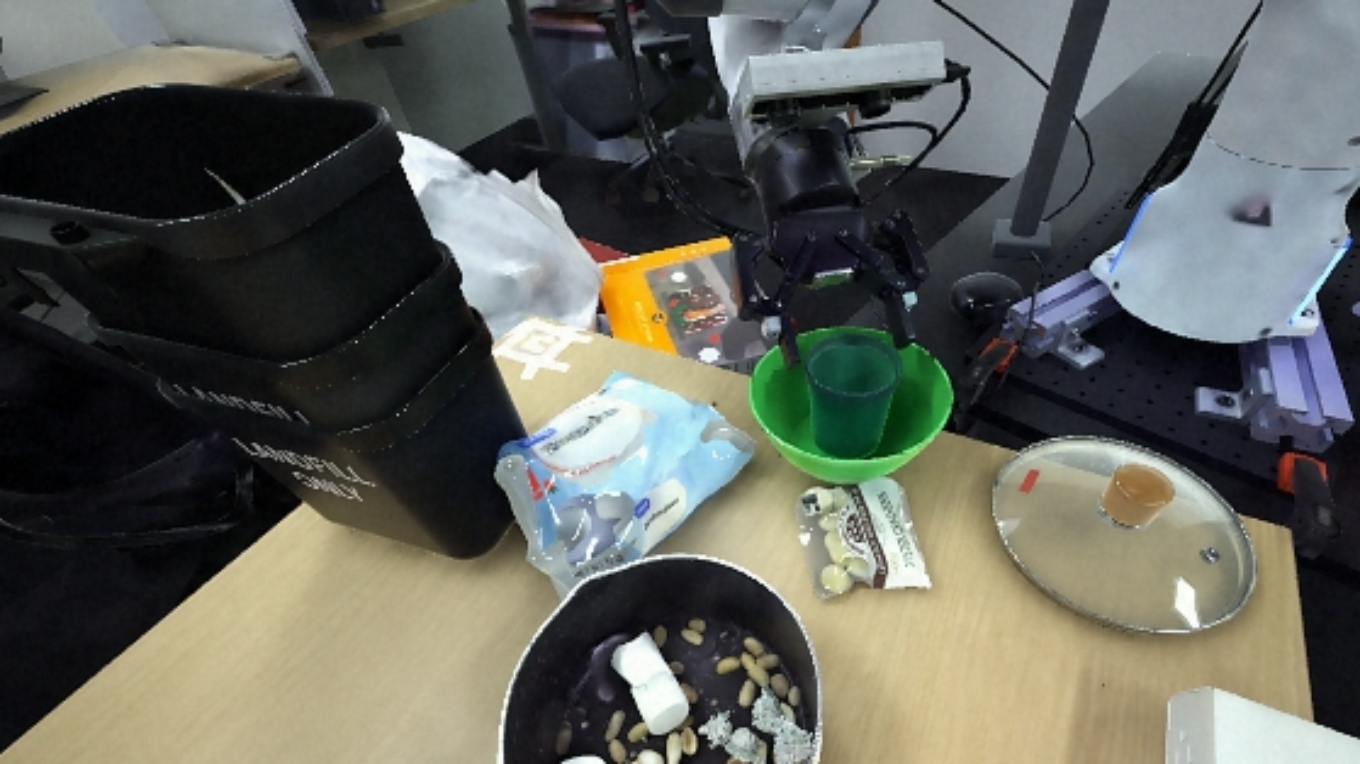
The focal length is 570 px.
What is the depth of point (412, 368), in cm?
32.3
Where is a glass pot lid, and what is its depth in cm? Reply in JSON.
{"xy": [1120, 555], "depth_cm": 38.2}
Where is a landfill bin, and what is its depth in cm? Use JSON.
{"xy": [363, 395], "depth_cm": 30.3}
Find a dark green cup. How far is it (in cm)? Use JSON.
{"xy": [847, 366], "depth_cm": 48.0}
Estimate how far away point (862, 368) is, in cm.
47.8
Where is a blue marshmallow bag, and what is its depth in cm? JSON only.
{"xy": [582, 514], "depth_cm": 39.4}
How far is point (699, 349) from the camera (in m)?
0.832
